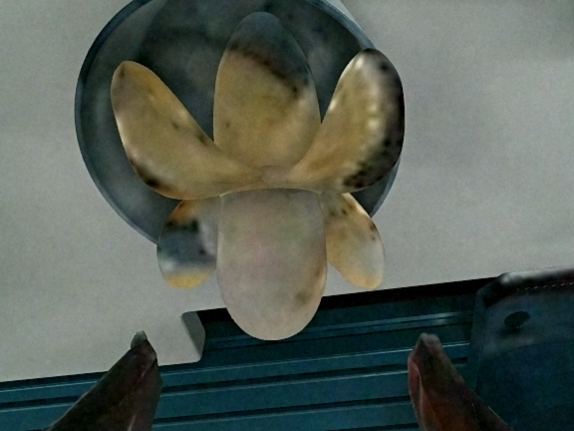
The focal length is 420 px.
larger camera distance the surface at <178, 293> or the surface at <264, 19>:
the surface at <178, 293>
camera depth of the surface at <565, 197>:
8.6 inches
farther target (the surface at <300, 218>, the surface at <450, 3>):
the surface at <450, 3>
